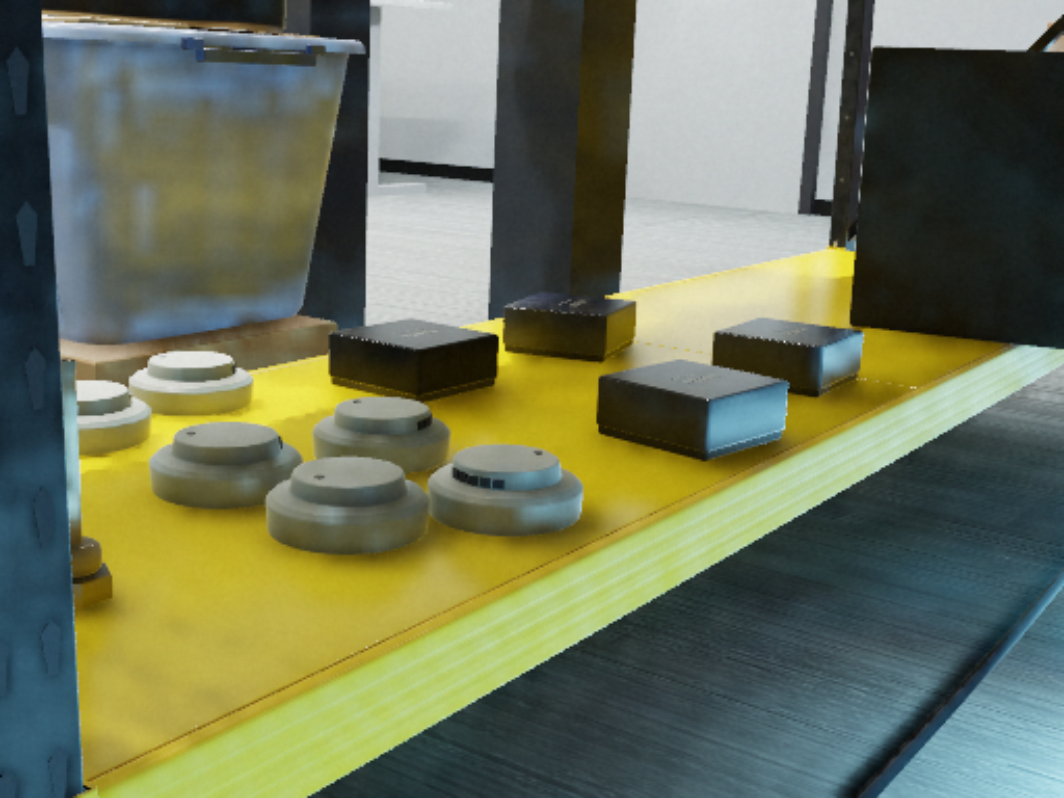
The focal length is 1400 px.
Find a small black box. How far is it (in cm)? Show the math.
Location: (672, 395)
Opposite edges: (598, 391), (783, 428)
Span in pixels = √((783 - 598)² + (428 - 391)²) = 189 px
Physical span ≈ 14.6 cm
Depth = focal length · physical span / span in pixels = 1400 · 14.6 / 189 = 108.1 cm
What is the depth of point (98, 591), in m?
0.71
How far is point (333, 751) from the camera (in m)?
0.65
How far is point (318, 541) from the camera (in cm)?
79.7
